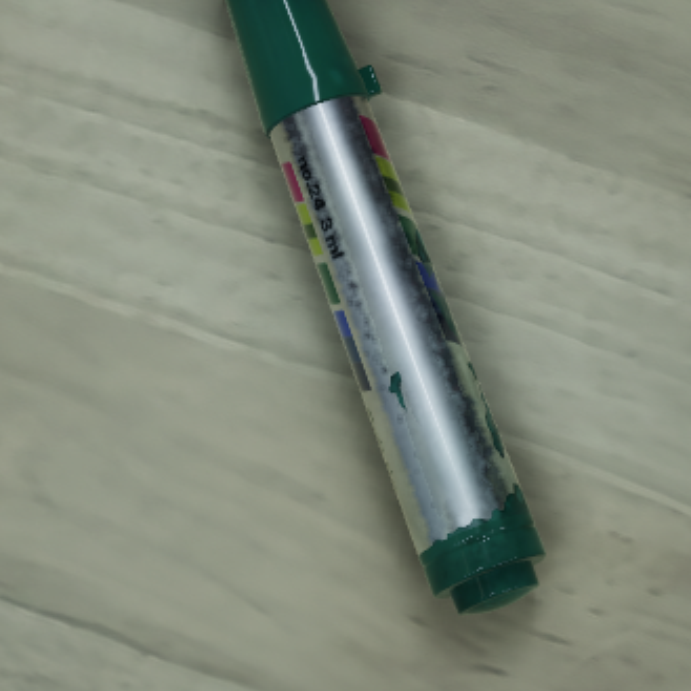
From where this photo was taken, how far away is pixel (509, 288)? [centimeters] Roughly is fine.
=> 62 centimeters
Depth estimate for pixel (240, 622), please. [centimeters] Roughly is fine.
=> 61 centimeters
does the marker pen at (408, 341) exceed 120 centimeters in distance from the camera
(yes/no)
=> No
Estimate, in the real 3D scene, the distance from pixel (240, 622) to pixel (557, 440). [centimeters] Roughly is fine.
=> 6 centimeters
